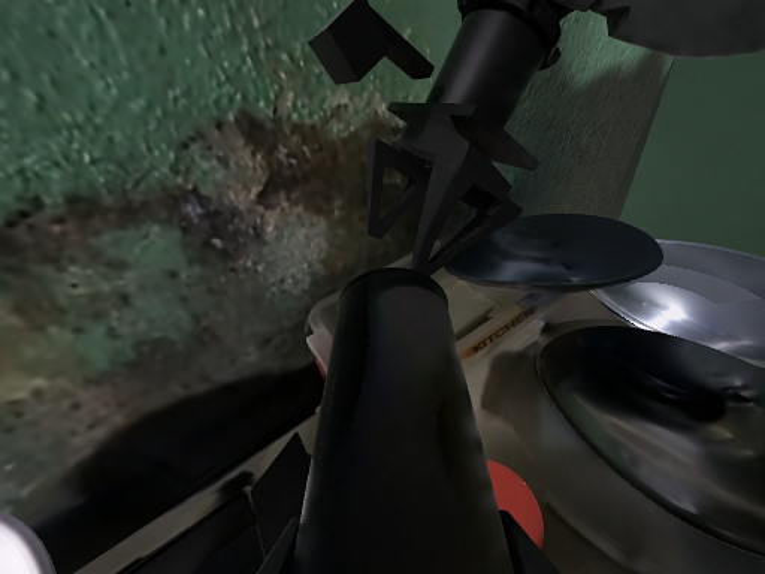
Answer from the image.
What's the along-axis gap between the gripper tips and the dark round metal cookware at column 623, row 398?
Close to 179 millimetres.
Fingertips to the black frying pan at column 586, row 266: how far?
351 millimetres.
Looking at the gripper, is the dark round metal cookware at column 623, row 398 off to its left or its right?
Should be right.
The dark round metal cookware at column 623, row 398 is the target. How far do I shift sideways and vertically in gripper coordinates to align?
Move 247 millimetres right and 90 millimetres down.
